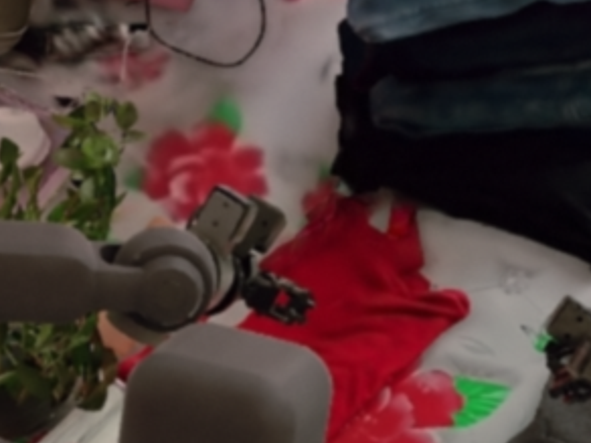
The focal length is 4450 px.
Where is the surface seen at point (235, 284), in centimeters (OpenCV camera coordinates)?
(-5.5, 5.8, 410.1)

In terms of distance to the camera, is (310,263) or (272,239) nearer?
(272,239)

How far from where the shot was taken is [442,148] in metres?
4.509

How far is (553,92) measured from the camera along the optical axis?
446.4cm

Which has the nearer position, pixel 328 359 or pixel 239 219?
pixel 239 219

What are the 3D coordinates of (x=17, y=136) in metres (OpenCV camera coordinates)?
(-0.286, -0.087, 4.581)

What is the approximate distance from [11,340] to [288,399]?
0.821 metres

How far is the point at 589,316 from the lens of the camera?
4.193m

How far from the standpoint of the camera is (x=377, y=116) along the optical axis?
4492 millimetres

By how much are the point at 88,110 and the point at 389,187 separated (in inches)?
14.84

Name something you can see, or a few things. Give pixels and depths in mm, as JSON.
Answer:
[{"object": "leafy plant", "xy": [96, 146], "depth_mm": 4316}]

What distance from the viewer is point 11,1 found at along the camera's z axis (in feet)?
15.272

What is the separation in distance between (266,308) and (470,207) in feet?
1.414

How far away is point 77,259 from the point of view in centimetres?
395.0

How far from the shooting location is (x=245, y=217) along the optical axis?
13.295 ft

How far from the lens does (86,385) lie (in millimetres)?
4258

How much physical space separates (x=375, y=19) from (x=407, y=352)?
0.344m
